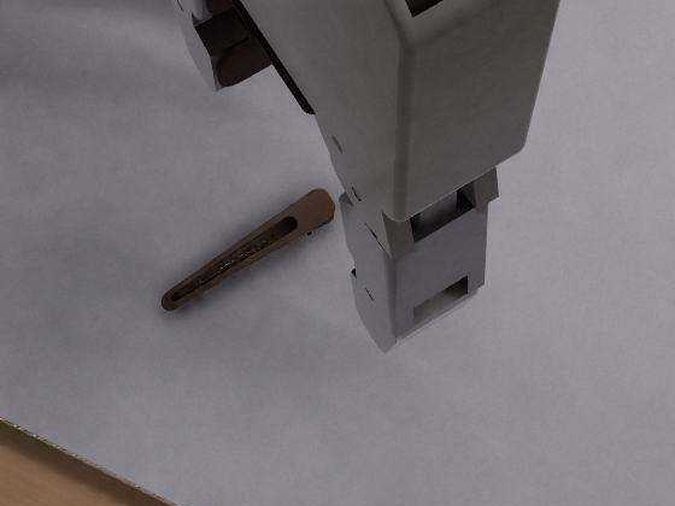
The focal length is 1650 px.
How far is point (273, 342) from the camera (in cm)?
66.2
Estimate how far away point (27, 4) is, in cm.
67.9
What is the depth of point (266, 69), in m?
0.682
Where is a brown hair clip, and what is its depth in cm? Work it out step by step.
Location: (318, 206)
Endpoints: (166, 309), (332, 198)
Span in pixels = sqrt((332 - 166)^2 + (309 - 198)^2) = 200 px
Physical span ≈ 8.0 cm
Distance = focal length * physical span / span in pixels = 1650 * 8.0 / 200 = 66.0 cm
